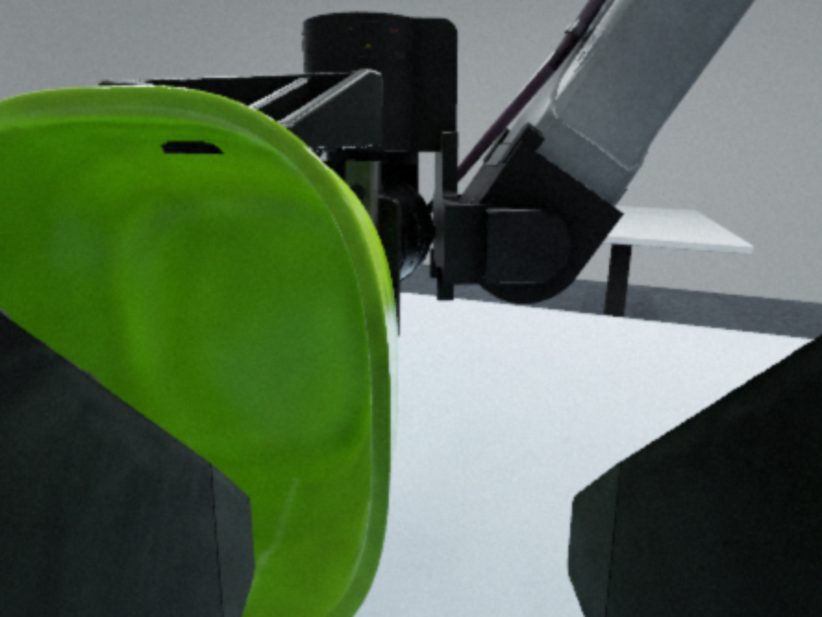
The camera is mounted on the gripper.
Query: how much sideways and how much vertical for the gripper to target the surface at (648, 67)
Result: 109 mm to the right and 82 mm up.
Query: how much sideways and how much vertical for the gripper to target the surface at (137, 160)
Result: 54 mm to the left and 41 mm up.
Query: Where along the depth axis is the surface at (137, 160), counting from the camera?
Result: 119 mm.
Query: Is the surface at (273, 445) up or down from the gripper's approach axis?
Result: Down.
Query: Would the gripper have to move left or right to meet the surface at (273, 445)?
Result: Left.
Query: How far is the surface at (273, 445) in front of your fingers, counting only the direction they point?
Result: 56 mm.
